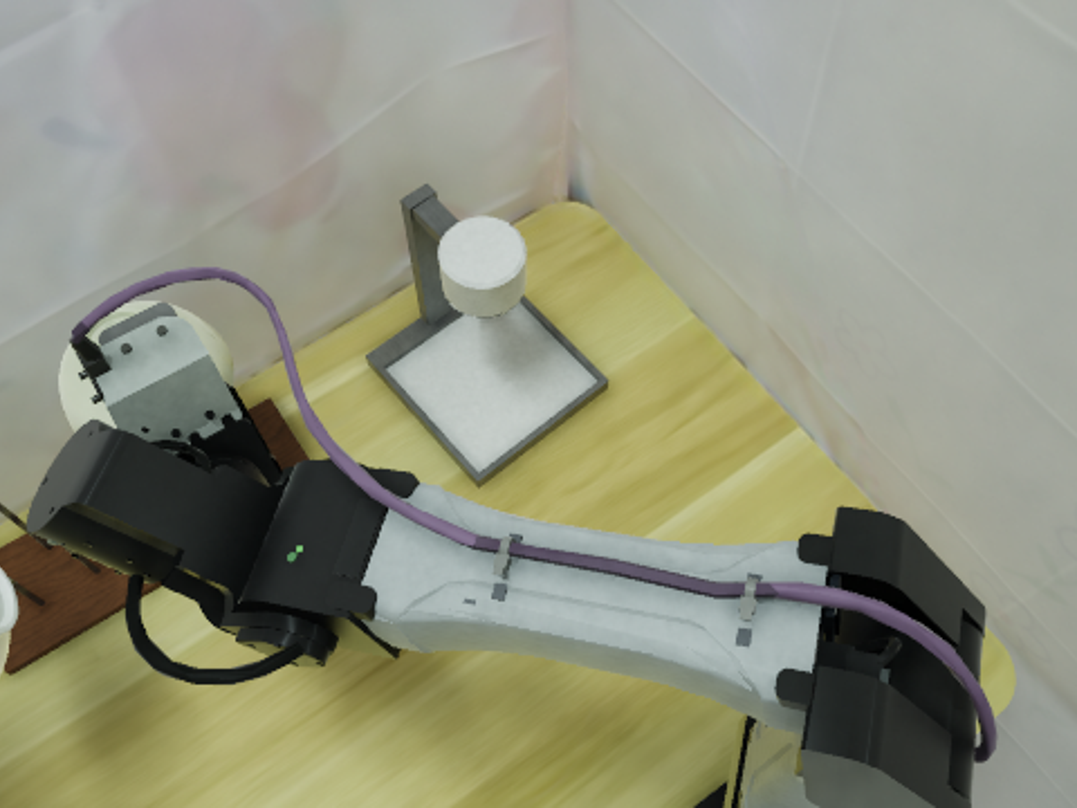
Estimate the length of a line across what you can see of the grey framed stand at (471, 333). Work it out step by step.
True span ~ 19.5 cm
Edges: (408, 252), (549, 434)
Span in the image = sqrt((549 - 408)**2 + (434 - 252)**2) = 230 px
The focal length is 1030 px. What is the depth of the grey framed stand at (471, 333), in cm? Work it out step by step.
Distance from the camera = focal length * true span / span in the image = 1030 * 19.5 / 230 = 87.3 cm
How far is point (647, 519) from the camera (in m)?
0.866
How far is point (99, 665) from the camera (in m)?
0.805
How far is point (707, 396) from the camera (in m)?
0.920
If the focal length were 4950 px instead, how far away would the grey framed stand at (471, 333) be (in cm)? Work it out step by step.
Distance from the camera = focal length * true span / span in the image = 4950 * 19.5 / 230 = 419.7 cm
